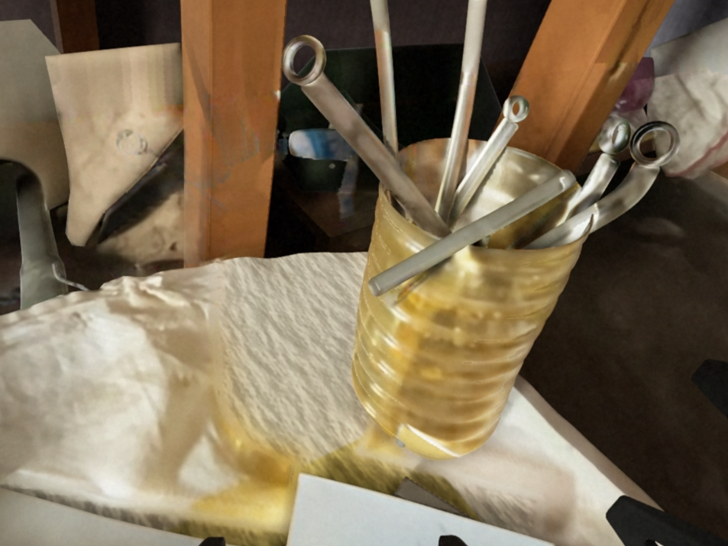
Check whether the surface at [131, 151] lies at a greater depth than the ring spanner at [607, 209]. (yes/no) yes
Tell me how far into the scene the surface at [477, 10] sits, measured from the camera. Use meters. 0.270
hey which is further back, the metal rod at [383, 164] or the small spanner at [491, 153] small spanner
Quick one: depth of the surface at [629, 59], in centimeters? 43.3
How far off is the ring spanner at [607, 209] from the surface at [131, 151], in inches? 13.4
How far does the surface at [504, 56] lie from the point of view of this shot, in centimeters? 129.1
